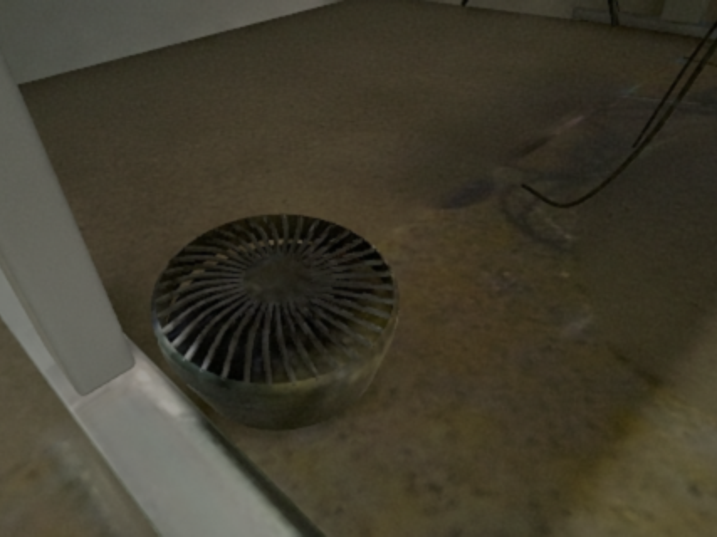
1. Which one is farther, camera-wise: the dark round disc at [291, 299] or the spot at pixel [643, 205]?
the spot at pixel [643, 205]
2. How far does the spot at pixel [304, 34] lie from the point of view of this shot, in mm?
1453 millimetres
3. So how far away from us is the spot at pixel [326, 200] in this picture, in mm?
719 millimetres
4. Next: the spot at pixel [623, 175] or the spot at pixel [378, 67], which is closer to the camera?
the spot at pixel [623, 175]
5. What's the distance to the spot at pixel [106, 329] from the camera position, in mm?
402 millimetres
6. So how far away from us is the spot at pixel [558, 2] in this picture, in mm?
1420 millimetres
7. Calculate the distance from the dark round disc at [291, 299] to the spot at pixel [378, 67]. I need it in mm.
899 millimetres
